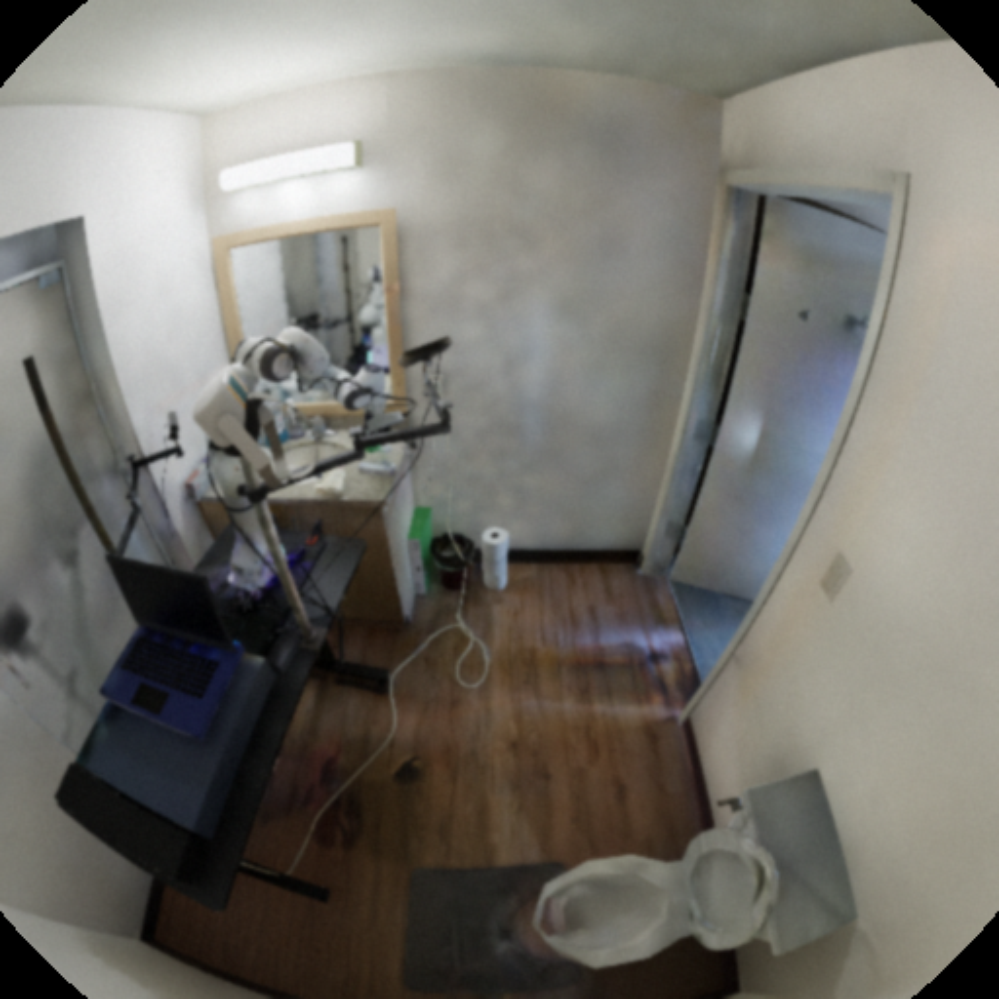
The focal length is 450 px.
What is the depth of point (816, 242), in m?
1.214
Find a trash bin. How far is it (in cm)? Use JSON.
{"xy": [445, 547], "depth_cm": 234.8}
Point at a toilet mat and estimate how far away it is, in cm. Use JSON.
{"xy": [461, 906], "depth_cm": 109.6}
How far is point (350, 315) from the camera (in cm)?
170.2
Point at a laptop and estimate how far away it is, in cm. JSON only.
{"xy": [166, 683], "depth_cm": 80.7}
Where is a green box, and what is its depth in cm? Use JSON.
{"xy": [416, 537], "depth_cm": 208.5}
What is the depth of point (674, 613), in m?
2.232
